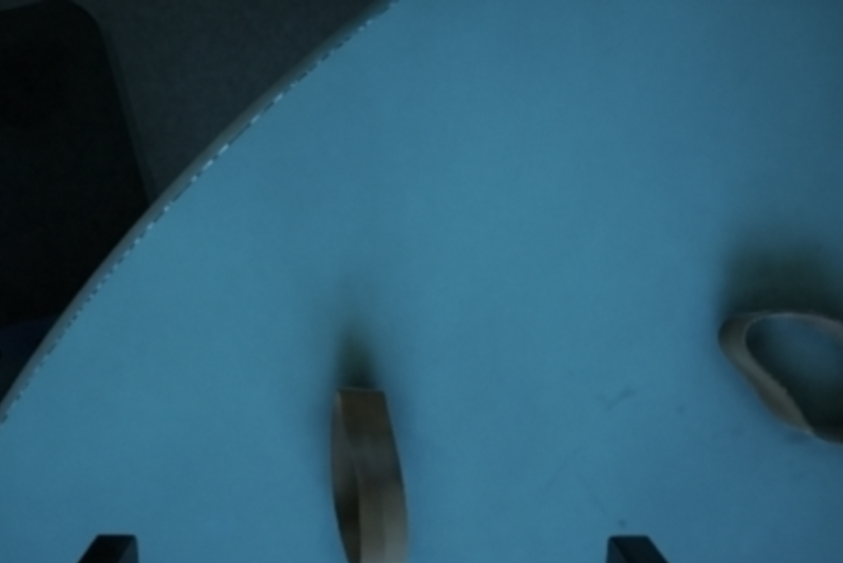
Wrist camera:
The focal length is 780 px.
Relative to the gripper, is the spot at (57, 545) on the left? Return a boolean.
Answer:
True
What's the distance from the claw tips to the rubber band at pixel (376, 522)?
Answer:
1.8in away.
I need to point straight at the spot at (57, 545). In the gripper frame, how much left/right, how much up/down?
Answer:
Move the gripper 3.7in left and 1.4in down.
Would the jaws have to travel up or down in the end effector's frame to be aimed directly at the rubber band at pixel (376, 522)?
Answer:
You'd move down.
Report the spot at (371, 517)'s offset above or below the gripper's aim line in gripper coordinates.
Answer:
It's 0.5in down in the gripper's frame.
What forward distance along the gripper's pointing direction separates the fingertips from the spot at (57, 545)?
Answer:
Approx. 2.8in.
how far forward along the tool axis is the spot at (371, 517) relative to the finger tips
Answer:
1.7in along the approach axis.
